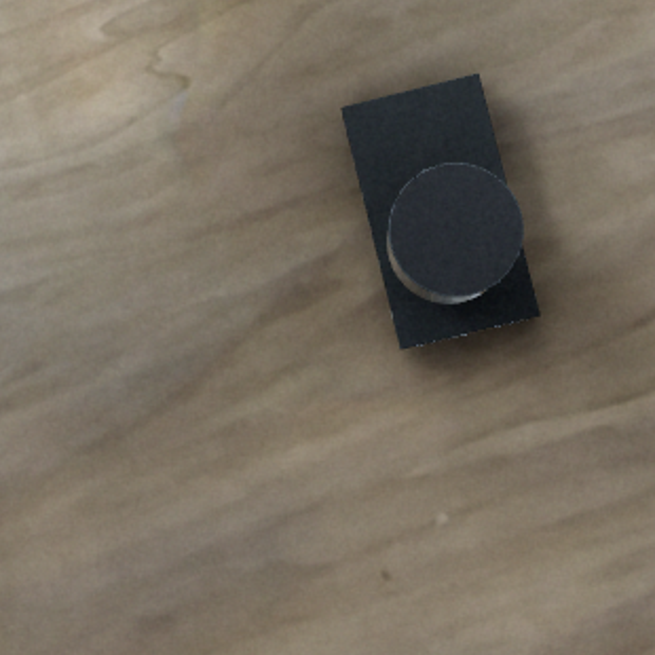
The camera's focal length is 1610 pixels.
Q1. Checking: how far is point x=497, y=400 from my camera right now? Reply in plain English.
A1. 76.8 cm from the camera.

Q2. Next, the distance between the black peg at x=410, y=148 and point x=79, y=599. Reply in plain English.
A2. Close to 26.6 cm.

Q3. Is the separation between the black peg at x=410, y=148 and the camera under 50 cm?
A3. no

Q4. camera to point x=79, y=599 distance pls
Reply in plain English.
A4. Point x=79, y=599 sits about 77.2 cm away.

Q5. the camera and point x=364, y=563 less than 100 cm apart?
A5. yes

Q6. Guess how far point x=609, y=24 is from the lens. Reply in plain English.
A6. I'd estimate 77.0 cm.

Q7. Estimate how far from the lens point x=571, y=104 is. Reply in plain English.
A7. Depth: 77.0 cm.

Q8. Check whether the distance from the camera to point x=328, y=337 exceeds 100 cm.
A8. no

